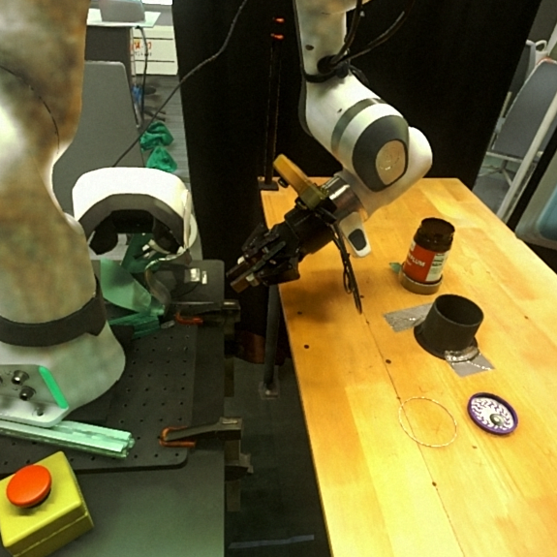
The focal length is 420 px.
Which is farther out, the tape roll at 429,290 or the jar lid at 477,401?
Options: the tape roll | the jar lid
the tape roll
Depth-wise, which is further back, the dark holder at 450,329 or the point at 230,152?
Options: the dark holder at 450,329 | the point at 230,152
the point at 230,152
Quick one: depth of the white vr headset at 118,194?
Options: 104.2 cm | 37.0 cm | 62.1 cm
62.1 cm
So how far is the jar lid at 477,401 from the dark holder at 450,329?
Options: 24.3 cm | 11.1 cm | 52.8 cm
11.1 cm
